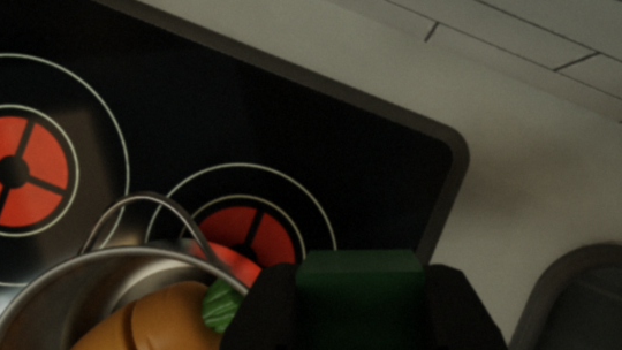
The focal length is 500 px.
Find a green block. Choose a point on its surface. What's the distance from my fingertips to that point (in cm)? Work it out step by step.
Where the fingertips would meet: at (361, 289), depth ≈ 15.5 cm
Green block: at (362, 319), depth ≈ 14.0 cm
Ahead = object depth - fingertip depth = 14.0 - 15.5 = -1.5 cm
Right of the fingertips ≈ 0.0 cm
Down from the fingertips ≈ 0.5 cm
Distance = √(ahead² + right² + down²) = √((-1.5)² + 0.0² + 0.5²) = 1.6 cm
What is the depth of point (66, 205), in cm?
23.1
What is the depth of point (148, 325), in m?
0.197
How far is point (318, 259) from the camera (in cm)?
15.9
